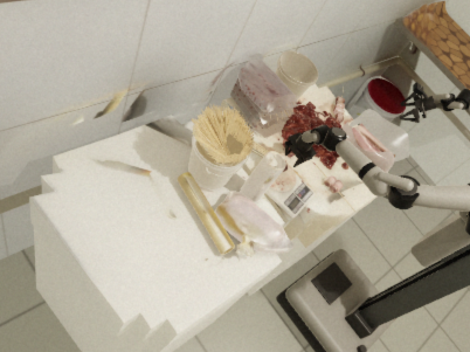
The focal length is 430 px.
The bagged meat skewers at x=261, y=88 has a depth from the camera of 1.65m.
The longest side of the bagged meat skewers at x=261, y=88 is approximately 0.23m.
